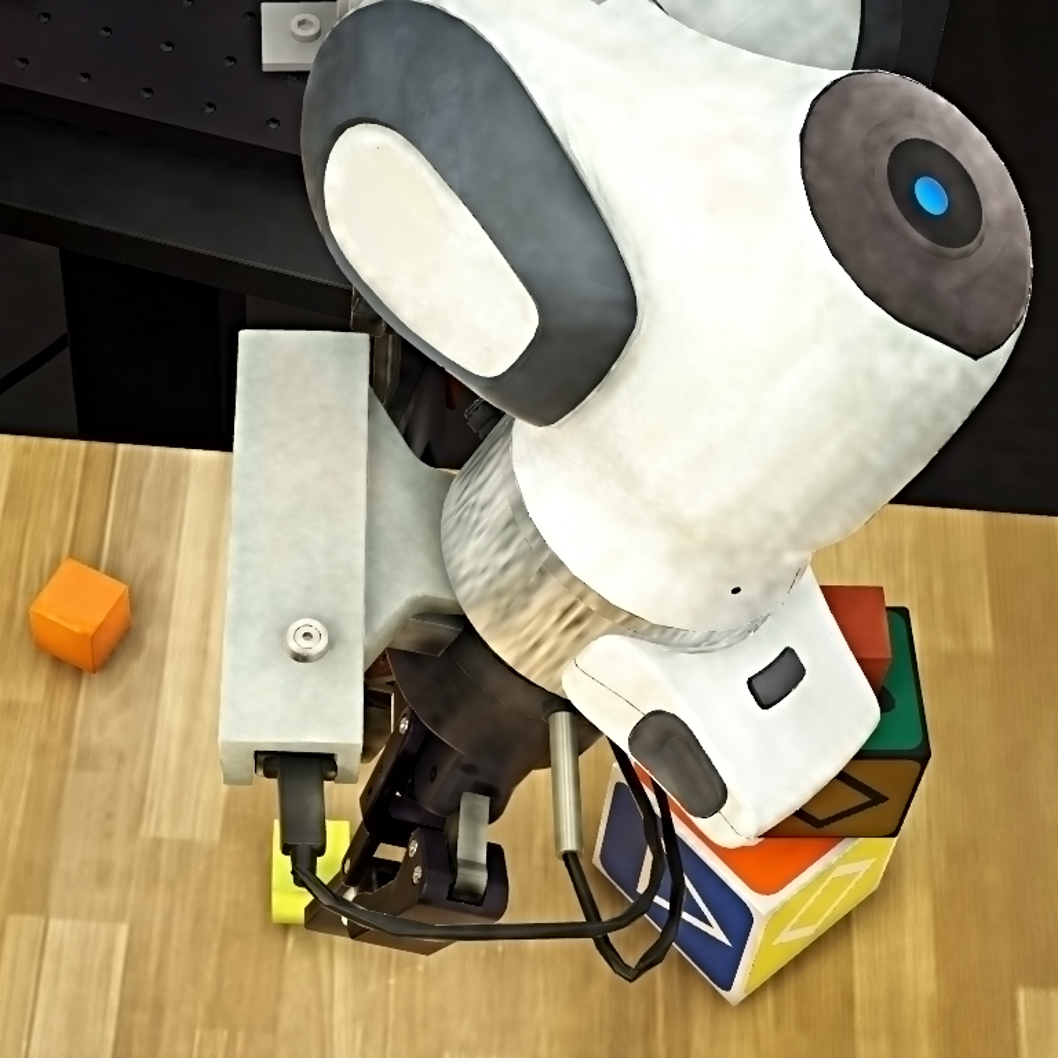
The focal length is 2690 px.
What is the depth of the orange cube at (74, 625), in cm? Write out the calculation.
Actual size ≈ 3.5 cm
Edge pixels: (59, 657), (101, 573)
Size in the image = √((101 − 59)² + (657 − 573)²) = 94 px
Distance = focal length × actual size ÷ size in the image = 2690 × 3.5 ÷ 94 = 100.2 cm
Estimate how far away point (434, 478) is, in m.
0.742
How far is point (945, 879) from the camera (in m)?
0.918
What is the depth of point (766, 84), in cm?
62.0
